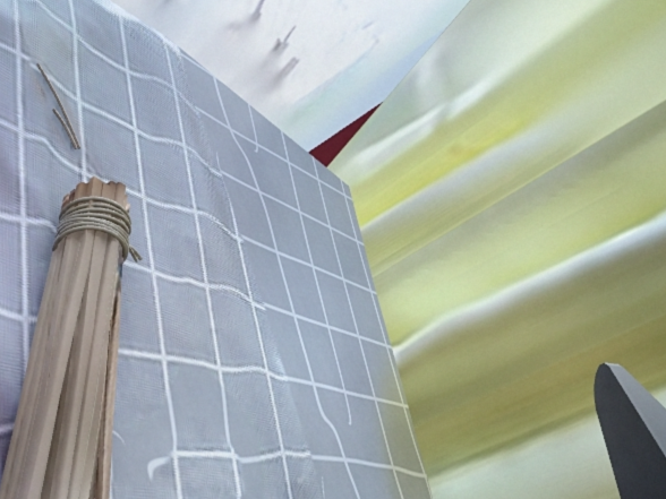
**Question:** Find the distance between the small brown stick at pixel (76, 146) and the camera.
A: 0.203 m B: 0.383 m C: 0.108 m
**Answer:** B

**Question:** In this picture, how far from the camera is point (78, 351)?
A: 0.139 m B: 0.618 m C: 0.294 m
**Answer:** C

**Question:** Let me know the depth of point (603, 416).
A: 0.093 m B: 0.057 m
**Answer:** A

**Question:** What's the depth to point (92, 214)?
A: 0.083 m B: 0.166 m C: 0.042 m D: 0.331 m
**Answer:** D

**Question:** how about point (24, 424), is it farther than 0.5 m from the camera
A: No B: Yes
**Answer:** A

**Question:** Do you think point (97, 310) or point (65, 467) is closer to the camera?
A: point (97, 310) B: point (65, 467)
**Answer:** B

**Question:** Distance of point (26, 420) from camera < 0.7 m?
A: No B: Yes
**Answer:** B

